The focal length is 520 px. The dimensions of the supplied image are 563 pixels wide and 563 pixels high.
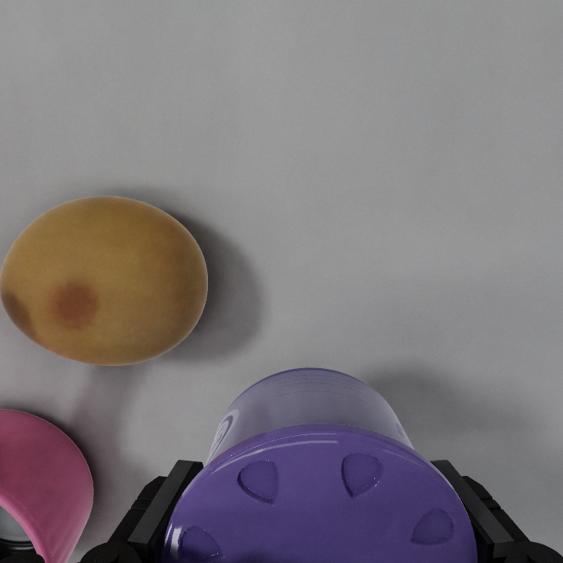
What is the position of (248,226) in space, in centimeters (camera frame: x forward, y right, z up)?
(22.1, -1.4, 2.3)

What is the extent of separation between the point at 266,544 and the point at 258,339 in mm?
118

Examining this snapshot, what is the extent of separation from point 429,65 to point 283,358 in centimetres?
13.5

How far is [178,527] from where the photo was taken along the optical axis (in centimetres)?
12.3

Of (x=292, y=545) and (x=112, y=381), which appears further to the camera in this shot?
(x=112, y=381)

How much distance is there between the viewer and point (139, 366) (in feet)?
0.781

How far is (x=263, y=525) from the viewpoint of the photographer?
12.0 cm

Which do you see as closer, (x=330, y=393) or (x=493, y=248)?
(x=330, y=393)

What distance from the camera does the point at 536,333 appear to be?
229mm

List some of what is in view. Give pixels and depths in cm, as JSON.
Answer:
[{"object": "yellow oval food", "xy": [83, 289], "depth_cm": 17.3}]

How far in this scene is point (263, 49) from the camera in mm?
205

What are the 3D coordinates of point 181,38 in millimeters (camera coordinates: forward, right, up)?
(205, -39, 95)

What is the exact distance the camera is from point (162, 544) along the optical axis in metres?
0.126

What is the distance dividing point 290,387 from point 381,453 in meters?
0.041

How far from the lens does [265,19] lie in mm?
202

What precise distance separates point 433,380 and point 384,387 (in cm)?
2.2

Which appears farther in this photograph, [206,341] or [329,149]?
[206,341]

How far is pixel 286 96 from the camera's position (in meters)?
0.209
